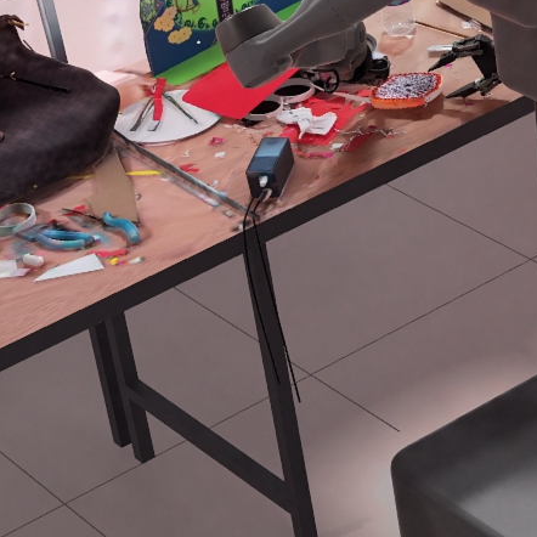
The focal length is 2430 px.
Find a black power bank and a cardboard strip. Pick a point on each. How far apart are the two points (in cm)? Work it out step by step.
Black power bank: pixel (271, 156), depth: about 409.3 cm
Cardboard strip: pixel (116, 203), depth: about 412.1 cm
Difference across the image: about 27.6 cm
Depth difference = 412.1 - 409.3 = 2.8 cm
Total distance = sqrt(difference across the image^2 + depth difference^2) = sqrt(27.6^2 + 2.8^2) = 27.7 cm
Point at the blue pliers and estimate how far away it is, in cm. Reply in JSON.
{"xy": [45, 232], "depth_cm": 405.0}
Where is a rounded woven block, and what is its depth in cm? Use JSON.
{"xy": [403, 95], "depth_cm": 427.3}
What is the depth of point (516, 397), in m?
4.40
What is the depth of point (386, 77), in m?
4.22
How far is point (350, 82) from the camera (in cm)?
415.1
